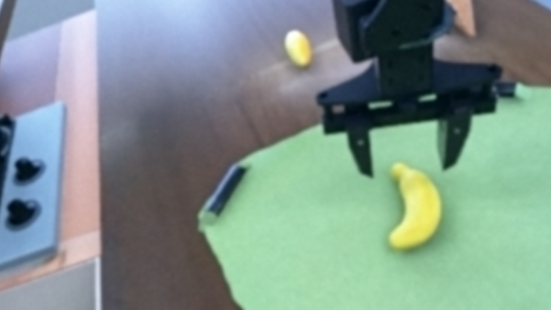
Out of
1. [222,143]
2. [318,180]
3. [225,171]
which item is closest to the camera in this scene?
[318,180]

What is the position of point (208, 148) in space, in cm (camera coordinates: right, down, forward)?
(-6.5, -0.5, 43.9)

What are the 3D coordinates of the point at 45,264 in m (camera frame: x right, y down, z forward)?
(-0.213, 0.101, 0.405)

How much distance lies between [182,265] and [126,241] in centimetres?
6.1

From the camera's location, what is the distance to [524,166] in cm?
35.7

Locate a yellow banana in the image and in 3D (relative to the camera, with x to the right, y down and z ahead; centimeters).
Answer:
[412, 180], at (9.2, 1.9, 33.9)

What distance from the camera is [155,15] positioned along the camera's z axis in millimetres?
668

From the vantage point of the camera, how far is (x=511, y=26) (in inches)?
18.95

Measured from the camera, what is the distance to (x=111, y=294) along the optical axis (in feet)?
1.109

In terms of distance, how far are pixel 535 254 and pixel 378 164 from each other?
122mm

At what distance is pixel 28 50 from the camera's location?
0.740 meters

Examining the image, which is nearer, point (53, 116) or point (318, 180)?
point (318, 180)

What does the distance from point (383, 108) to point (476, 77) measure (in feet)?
0.175

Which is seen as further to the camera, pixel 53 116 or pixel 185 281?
pixel 53 116

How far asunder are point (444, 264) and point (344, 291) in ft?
0.213

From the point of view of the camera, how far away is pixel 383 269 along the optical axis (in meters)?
0.315

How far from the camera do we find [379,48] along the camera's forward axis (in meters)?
0.237

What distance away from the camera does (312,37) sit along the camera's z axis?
1.769 ft
